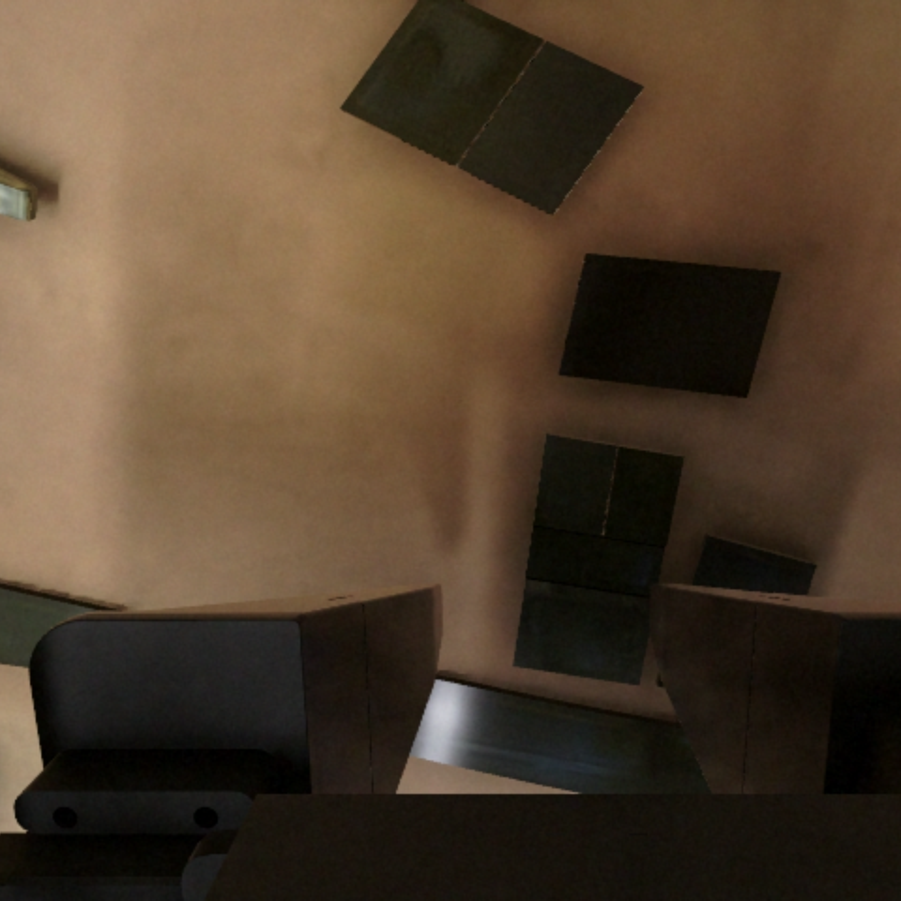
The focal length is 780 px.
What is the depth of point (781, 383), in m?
0.163
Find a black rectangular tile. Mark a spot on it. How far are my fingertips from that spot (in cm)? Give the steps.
Where the fingertips would meet: pixel (546, 602), depth ≈ 15.5 cm
Black rectangular tile: pixel (680, 305), depth ≈ 15.7 cm
Ahead = object depth − fingertip depth = 15.7 − 15.5 = 0.2 cm
Right of the fingertips ≈ 2.7 cm
Down from the fingertips ≈ -5.9 cm
Straight-line distance = √(ahead² + right² + down²) = √(0.2² + 2.7² + (-5.9)²) = 6.5 cm
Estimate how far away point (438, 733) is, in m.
0.177
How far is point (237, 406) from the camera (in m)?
0.164
